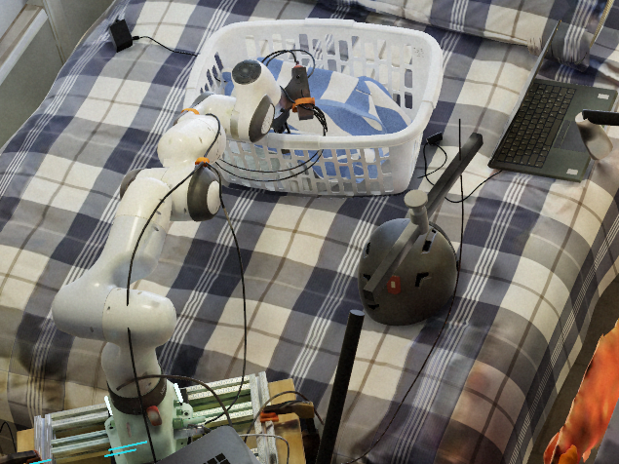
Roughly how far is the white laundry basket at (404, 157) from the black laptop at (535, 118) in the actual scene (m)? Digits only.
0.41
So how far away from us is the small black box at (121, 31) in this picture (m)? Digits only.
4.93
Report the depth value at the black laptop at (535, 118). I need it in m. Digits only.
4.51
